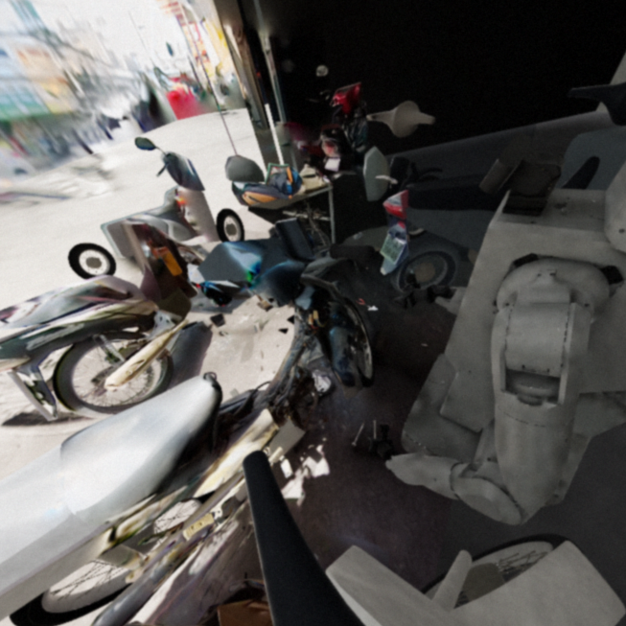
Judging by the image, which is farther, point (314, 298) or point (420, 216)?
point (420, 216)

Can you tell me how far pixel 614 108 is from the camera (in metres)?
1.11

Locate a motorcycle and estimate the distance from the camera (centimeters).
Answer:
[189, 456], 69.1 centimeters

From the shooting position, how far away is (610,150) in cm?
115.6

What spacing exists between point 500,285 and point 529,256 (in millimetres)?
77

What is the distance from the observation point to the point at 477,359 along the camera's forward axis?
63.1 centimetres

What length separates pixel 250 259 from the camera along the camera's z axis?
63.5cm

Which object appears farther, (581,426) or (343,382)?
(343,382)

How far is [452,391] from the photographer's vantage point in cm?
79.7

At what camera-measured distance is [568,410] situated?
1.099 ft

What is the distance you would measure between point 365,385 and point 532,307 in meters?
0.93

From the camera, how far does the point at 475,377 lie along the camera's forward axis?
2.229 feet

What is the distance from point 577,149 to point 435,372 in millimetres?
1534

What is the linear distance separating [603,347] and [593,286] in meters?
0.18

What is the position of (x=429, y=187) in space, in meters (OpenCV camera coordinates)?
(0.635, -0.661, 1.265)

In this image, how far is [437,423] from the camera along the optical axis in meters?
0.93

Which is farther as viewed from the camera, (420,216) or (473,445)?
(420,216)

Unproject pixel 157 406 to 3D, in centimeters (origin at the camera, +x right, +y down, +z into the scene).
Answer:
(-44.0, 27.5, 68.7)
